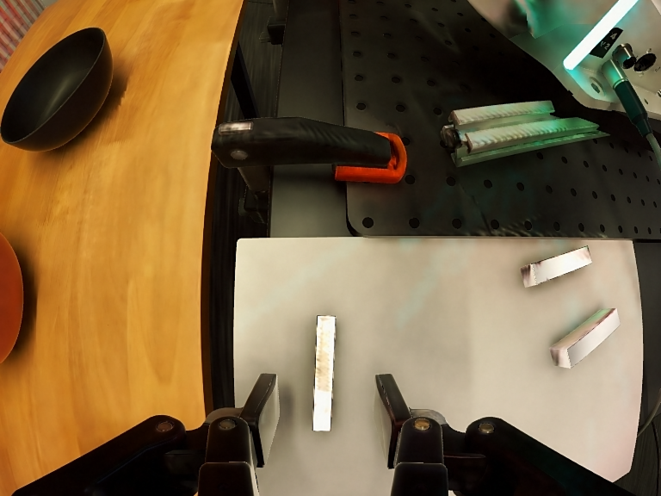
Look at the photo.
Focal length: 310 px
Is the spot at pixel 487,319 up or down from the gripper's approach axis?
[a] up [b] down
[a]
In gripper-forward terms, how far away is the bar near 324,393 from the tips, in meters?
0.011 meters
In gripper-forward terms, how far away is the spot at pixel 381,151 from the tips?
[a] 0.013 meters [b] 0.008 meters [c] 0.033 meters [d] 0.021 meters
[c]
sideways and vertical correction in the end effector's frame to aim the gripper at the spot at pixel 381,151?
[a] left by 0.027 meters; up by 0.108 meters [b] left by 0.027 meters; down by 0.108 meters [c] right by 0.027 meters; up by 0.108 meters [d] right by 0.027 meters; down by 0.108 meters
[c]
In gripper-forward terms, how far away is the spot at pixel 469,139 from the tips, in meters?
0.031 meters
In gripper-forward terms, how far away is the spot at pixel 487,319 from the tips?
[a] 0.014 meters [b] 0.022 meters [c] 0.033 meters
[c]
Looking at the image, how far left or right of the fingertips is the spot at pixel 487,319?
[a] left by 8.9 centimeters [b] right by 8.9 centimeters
[b]
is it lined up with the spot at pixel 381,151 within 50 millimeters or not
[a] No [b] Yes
[a]
